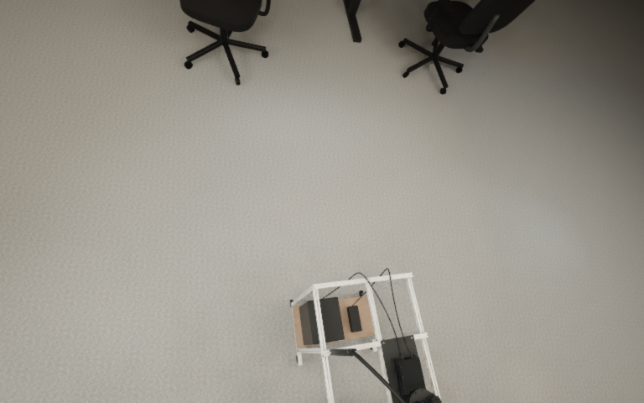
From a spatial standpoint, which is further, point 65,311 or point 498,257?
point 498,257

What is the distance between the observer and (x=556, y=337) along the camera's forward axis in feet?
7.65

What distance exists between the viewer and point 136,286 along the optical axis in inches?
72.90

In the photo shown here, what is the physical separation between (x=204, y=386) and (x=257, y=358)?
11.36 inches

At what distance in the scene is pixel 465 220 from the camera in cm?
254.0

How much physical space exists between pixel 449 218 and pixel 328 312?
1.30 m

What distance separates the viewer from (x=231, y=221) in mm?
2118

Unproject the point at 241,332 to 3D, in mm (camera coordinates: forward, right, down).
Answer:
(1884, -445, 730)

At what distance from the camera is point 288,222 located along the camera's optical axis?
2205 millimetres

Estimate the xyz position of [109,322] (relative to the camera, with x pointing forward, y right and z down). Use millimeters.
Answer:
(1757, -1103, 628)

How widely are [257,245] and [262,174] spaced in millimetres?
499

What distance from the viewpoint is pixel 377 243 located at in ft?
7.53

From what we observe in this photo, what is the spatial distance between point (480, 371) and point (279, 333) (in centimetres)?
127.8

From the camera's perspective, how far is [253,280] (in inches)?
79.16

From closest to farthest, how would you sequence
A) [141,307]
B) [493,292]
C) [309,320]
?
[309,320] → [141,307] → [493,292]

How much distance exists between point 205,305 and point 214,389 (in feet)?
1.40

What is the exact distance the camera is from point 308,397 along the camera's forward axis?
1.83 meters

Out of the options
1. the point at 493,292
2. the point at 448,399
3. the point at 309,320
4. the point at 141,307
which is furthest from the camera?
the point at 493,292

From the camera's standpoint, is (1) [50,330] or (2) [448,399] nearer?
(1) [50,330]

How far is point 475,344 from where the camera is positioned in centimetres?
217.4

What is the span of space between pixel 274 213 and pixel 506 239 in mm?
1746

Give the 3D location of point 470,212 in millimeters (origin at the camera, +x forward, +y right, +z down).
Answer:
(2577, 1126, 86)

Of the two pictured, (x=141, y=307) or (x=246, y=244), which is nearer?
(x=141, y=307)
